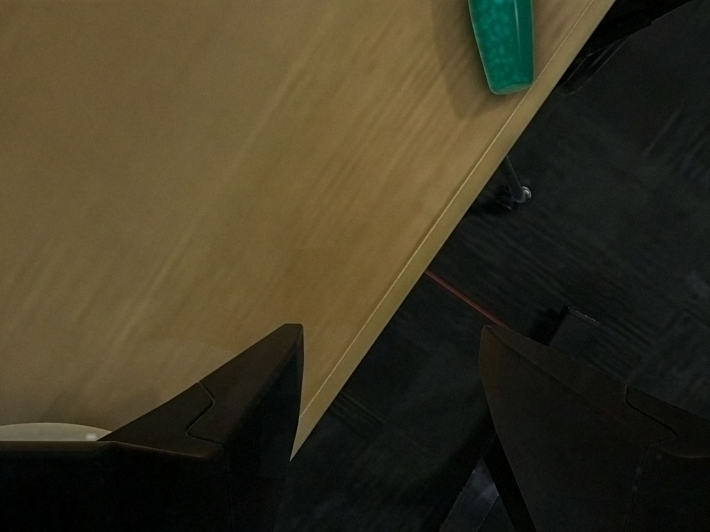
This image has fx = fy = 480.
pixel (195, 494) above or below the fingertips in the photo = below
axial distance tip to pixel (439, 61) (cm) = 11.6
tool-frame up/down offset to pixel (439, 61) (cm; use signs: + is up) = 6.6
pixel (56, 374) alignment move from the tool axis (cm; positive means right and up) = (-14.2, -6.7)
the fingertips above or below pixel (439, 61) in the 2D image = below
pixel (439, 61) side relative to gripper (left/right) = right
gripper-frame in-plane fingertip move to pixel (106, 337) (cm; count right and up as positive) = (-11.7, -4.9)
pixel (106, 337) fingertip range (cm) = 16.1
